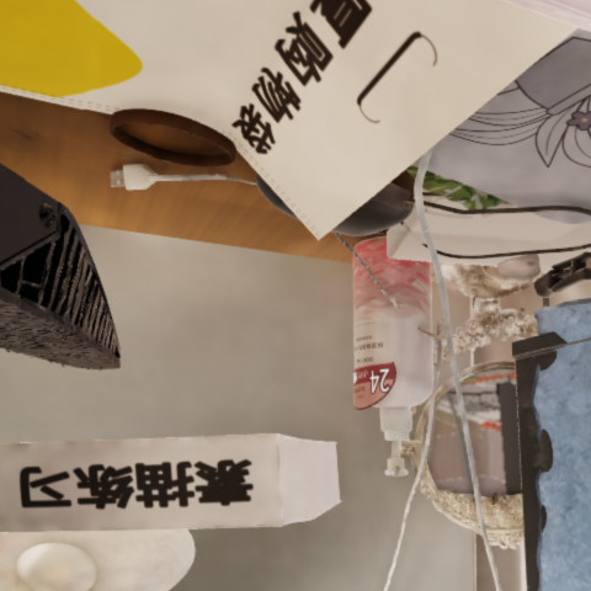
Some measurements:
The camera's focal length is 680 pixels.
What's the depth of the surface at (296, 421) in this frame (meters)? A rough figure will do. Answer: 0.58
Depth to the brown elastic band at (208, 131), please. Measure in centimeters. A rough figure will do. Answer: 38
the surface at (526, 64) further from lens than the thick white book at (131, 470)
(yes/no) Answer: Yes
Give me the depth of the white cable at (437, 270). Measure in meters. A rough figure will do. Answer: 0.47
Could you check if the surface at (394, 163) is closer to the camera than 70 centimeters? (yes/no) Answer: Yes
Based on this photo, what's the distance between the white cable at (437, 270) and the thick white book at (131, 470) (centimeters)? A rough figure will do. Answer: 34
